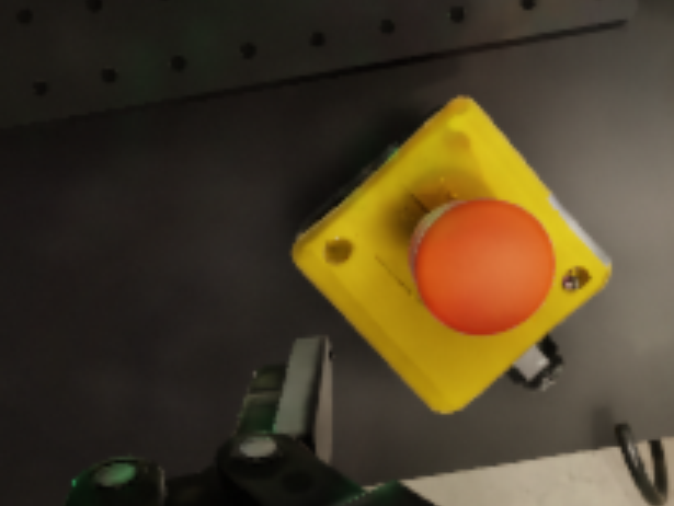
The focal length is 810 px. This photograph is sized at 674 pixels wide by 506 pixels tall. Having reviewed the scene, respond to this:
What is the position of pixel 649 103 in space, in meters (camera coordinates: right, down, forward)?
(0.118, -0.056, 0.305)

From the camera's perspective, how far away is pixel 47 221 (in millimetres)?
320

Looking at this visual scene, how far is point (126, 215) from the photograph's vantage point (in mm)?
319

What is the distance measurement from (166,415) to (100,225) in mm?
78

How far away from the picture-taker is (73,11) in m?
0.302

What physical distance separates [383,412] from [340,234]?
9.6 centimetres

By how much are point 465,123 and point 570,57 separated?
0.267 feet

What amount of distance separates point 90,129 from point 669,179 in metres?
0.220

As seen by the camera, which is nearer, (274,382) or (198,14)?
(274,382)

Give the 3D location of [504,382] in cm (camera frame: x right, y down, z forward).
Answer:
(6.6, 5.1, 31.4)

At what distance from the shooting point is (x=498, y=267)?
0.679ft

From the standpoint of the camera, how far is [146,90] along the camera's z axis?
30.2 centimetres

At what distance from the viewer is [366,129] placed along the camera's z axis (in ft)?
1.023

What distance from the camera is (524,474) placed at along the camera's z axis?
1.096m

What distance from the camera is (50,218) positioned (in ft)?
1.051
